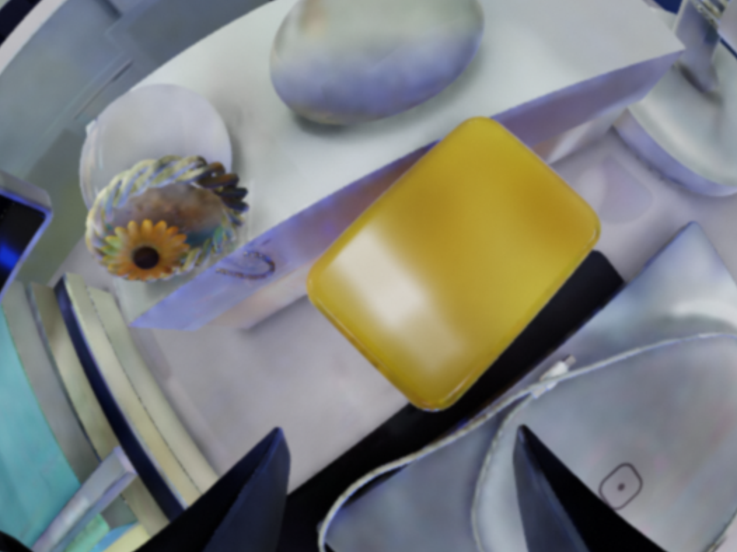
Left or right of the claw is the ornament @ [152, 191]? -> left
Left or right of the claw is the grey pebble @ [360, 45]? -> left
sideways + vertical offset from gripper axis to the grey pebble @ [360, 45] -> left by 0.4 inches / up by 4.1 inches
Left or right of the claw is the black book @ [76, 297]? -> left
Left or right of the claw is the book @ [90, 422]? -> left
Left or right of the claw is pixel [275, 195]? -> left
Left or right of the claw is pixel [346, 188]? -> left
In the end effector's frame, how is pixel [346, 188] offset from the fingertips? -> left by 0.7 inches / up by 2.2 inches / forward by 2.5 inches
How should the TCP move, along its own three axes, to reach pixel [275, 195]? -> left by 1.8 inches / up by 2.2 inches / forward by 2.4 inches
